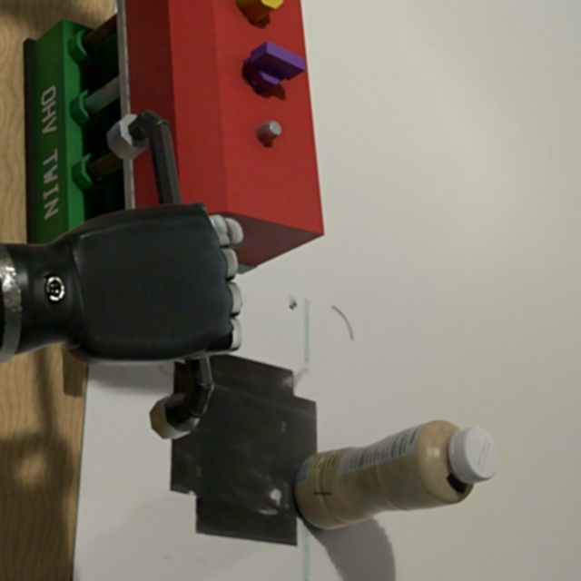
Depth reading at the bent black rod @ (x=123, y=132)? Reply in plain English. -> It's about 72.5 cm away.
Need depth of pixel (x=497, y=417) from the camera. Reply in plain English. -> 120.4 cm.
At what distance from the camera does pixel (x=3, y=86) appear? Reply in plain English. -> Estimated at 90.6 cm.
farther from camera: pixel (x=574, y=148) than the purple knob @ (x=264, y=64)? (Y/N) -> Y
